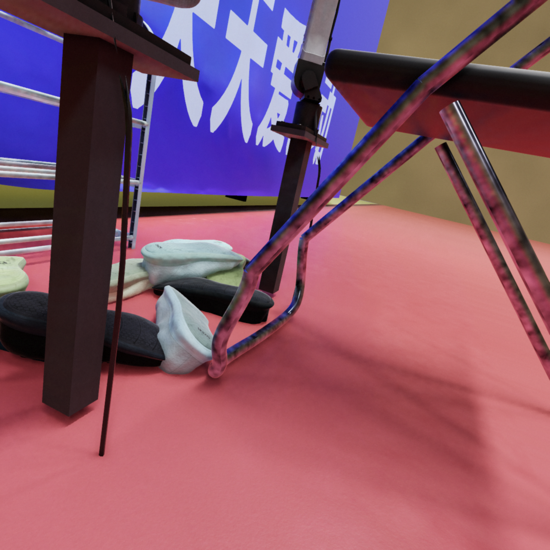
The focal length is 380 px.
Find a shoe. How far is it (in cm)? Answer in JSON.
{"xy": [178, 333], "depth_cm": 57.0}
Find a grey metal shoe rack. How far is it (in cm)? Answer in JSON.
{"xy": [139, 186], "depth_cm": 111.9}
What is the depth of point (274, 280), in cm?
99.4
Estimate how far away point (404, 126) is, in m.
0.654
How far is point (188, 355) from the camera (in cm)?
57.2
